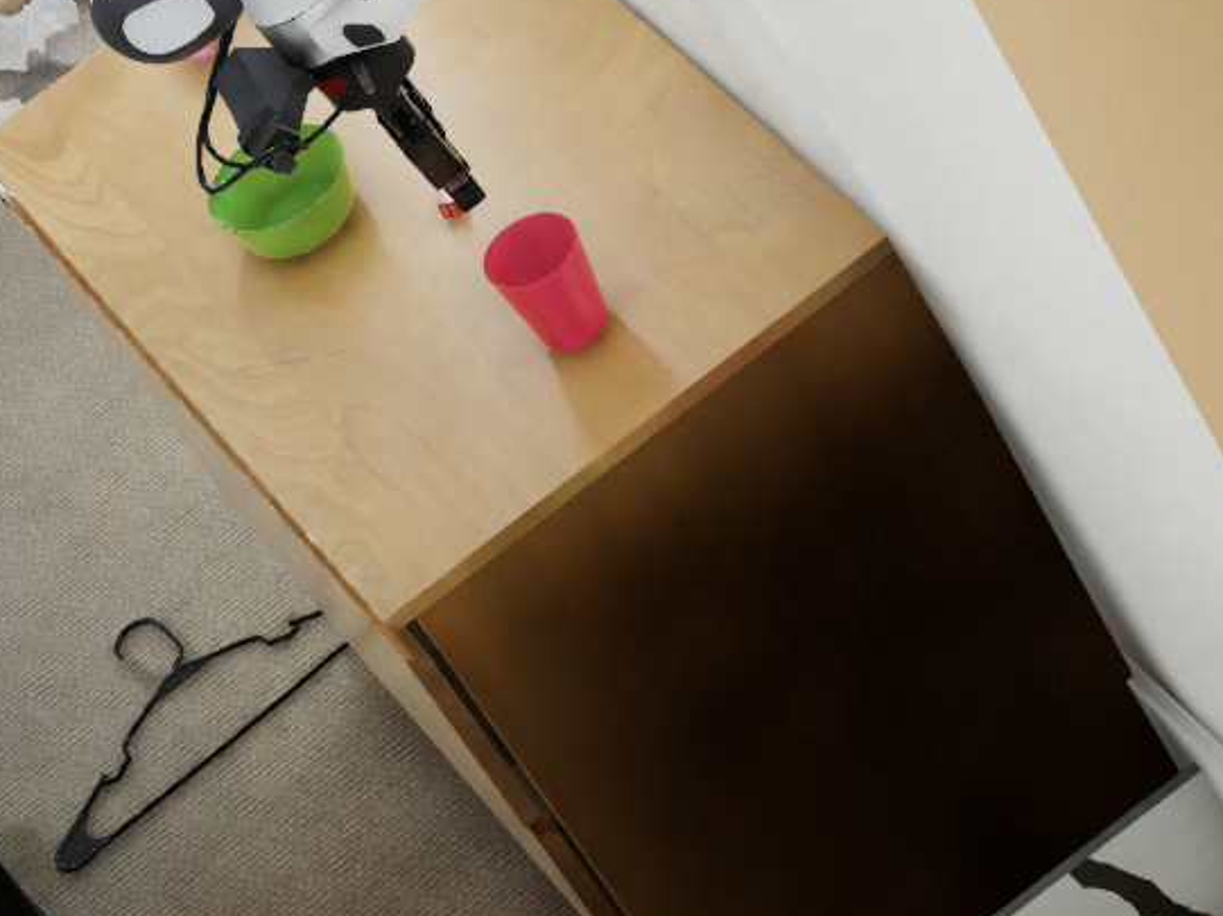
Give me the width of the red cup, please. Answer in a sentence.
A grasp on the red cup requires a jaw opening of about 0.07 meters.
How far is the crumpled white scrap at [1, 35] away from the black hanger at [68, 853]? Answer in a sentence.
The vector from the crumpled white scrap at [1, 35] to the black hanger at [68, 853] has a length of 1.22 meters.
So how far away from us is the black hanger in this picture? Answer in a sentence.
The distance from the camera to the black hanger is 4.61 meters.
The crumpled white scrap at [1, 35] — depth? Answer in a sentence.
From where the picture was taken, the crumpled white scrap at [1, 35] is about 5.47 meters away.
